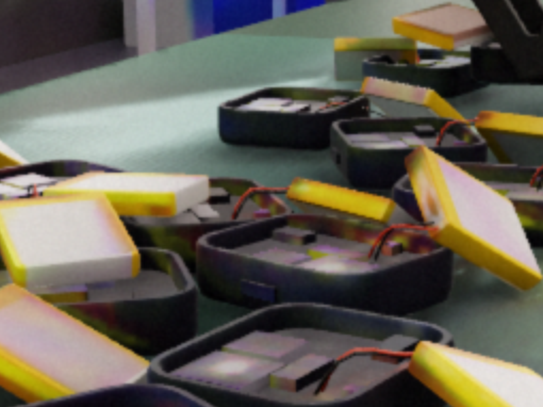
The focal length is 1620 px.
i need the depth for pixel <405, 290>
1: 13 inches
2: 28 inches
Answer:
1: 13 inches
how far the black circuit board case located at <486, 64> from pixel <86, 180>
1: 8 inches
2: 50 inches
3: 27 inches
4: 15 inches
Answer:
1: 8 inches
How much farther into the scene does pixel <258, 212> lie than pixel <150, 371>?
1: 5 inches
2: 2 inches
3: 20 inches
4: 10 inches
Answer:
1: 5 inches
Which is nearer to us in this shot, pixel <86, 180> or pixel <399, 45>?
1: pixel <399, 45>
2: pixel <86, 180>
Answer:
2: pixel <86, 180>
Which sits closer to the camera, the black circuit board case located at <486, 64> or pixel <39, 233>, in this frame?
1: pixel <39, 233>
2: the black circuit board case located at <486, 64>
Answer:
1: pixel <39, 233>
